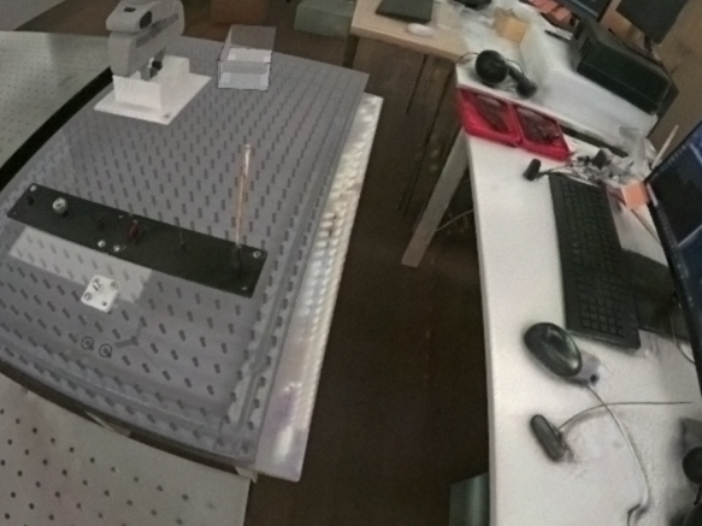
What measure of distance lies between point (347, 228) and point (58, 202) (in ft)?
1.41

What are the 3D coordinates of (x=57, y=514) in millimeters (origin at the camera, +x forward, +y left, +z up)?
(269, 285, -243)

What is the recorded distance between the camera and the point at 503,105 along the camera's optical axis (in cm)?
100.3

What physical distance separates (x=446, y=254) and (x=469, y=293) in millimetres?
192

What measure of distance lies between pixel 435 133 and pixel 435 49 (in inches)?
42.29

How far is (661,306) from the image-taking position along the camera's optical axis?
640 mm

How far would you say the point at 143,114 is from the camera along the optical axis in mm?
615

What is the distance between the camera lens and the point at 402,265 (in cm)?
153.3

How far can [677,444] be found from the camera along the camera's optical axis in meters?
0.47

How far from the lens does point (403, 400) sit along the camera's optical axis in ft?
3.96

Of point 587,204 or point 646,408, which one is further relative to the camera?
point 587,204

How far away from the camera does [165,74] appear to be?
687mm

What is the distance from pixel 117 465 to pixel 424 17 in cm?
146.7

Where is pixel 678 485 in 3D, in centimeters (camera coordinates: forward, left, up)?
(42.7, -49.9, -36.8)

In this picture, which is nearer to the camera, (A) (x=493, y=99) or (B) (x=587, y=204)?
(B) (x=587, y=204)

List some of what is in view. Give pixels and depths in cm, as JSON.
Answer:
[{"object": "red tool case", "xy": [523, 124], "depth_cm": 95.6}, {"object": "white box", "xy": [175, 82], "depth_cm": 64.2}, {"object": "clear container", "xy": [242, 49], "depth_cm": 81.5}, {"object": "small white square plate", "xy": [107, 297], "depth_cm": 41.2}, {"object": "black plate", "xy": [206, 258], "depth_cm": 47.5}, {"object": "keyboard", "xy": [599, 289], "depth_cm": 63.5}]

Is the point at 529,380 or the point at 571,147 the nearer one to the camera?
the point at 529,380

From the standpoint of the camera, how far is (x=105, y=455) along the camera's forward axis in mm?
320
